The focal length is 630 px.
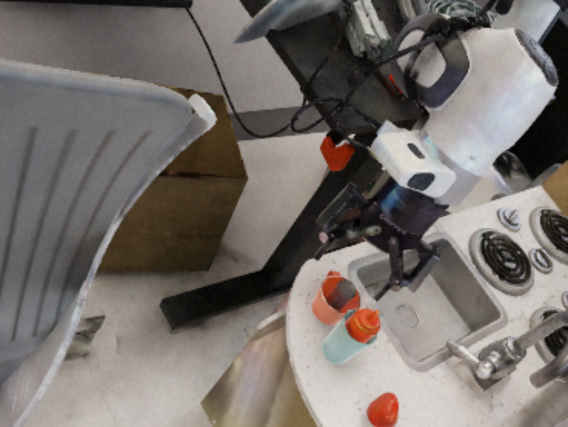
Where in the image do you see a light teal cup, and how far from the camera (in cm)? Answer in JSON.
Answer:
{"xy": [334, 352], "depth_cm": 75.7}

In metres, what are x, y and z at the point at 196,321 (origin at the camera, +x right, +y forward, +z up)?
(-0.190, 1.360, -0.235)

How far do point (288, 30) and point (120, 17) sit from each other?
1.132 m

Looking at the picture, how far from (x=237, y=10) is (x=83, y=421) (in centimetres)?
151.9

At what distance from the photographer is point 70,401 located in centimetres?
117.1

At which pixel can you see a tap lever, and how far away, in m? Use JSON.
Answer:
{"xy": [462, 353], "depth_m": 0.831}

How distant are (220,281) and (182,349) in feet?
0.690

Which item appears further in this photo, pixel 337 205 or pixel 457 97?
pixel 337 205

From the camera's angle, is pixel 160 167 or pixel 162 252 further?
pixel 162 252

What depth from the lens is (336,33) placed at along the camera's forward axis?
3.250 ft

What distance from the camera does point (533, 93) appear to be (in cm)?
60.9

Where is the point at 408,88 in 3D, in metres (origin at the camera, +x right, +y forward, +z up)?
(0.133, 0.672, 0.132)

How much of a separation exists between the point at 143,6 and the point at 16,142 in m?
1.767

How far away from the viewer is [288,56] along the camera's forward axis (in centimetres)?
89.6

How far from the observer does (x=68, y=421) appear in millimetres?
1147

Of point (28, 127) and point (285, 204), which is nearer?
point (28, 127)

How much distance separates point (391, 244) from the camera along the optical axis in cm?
73.3

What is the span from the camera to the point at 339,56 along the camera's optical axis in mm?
953

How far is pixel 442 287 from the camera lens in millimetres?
1041
